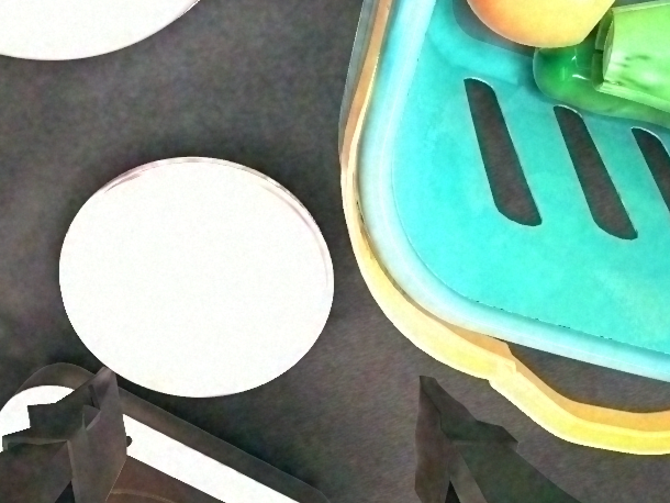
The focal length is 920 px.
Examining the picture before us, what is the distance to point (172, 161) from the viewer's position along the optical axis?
312mm

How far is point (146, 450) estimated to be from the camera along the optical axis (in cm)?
33.9

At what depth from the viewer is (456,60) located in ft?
1.014

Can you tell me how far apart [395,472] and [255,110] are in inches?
6.92

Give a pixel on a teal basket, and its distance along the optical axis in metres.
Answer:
[425,234], 0.215 metres

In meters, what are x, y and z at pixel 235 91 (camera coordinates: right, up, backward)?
(-0.034, 0.054, -0.313)

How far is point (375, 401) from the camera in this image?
381 millimetres

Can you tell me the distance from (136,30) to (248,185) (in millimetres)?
77

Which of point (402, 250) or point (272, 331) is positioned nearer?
point (402, 250)

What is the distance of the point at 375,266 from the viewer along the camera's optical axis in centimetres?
20.7

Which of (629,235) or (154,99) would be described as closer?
(154,99)

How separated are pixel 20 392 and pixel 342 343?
12.3cm

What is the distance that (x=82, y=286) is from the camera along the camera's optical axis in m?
0.330

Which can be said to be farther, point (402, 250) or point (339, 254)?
point (339, 254)

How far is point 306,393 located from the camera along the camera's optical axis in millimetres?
376

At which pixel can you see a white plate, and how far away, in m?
(199, 280), 0.340 m

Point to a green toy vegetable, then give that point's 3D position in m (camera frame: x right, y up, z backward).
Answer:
[667, 41], at (0.091, 0.058, -0.259)

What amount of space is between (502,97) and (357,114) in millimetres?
127

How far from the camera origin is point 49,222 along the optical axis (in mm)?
329

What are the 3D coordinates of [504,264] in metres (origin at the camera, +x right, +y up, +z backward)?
(0.042, -0.003, -0.229)
